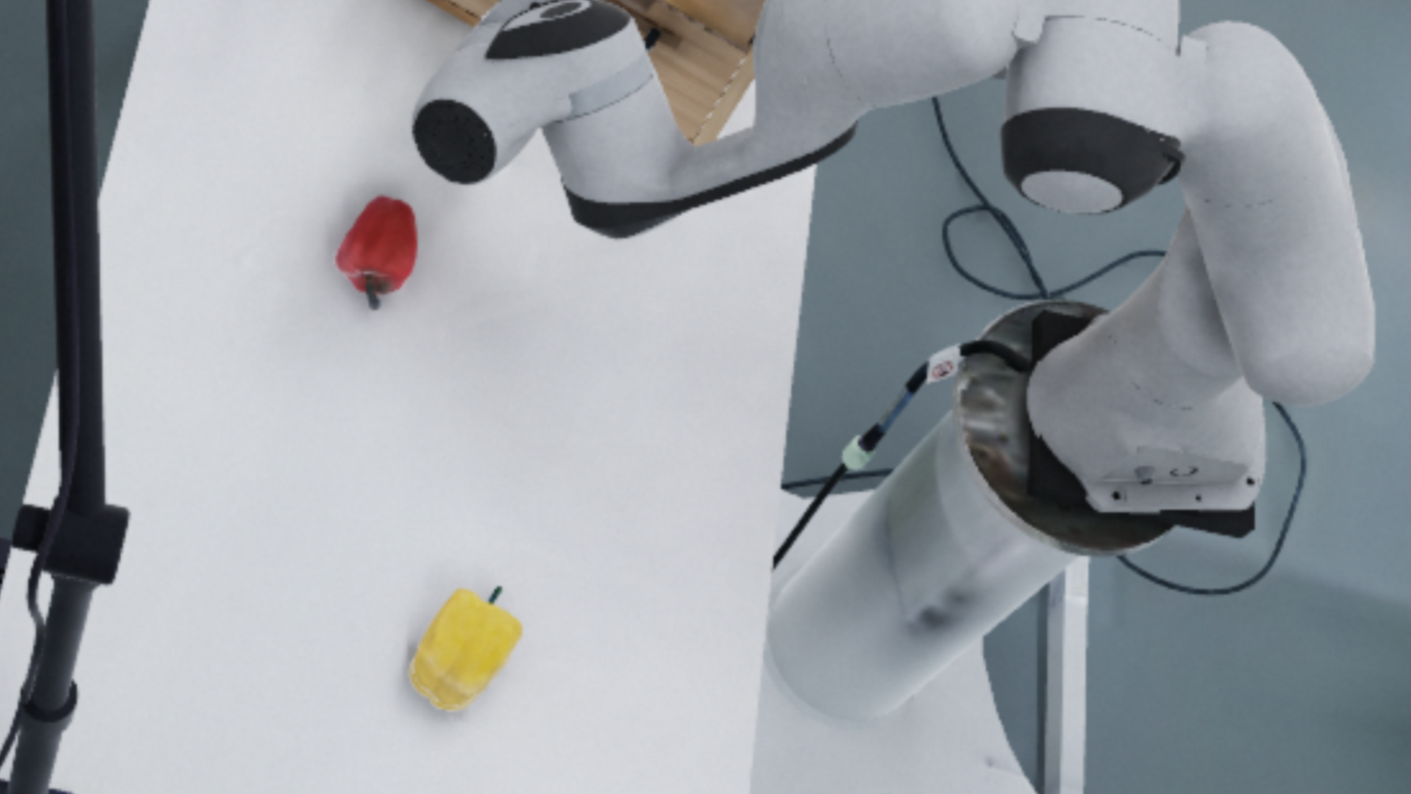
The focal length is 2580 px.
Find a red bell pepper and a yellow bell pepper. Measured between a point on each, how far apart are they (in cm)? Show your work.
Red bell pepper: at (380, 234), depth ≈ 209.9 cm
Yellow bell pepper: at (459, 649), depth ≈ 196.5 cm
Difference in the image plane ≈ 32.9 cm
Depth difference = 209.9 - 196.5 = 13.4 cm
Distance = √(difference in the image plane² + depth difference²) = √(32.9² + 13.4²) = 35.5 cm
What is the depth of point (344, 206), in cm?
216.8
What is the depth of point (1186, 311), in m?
2.047
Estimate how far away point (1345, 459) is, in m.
3.252
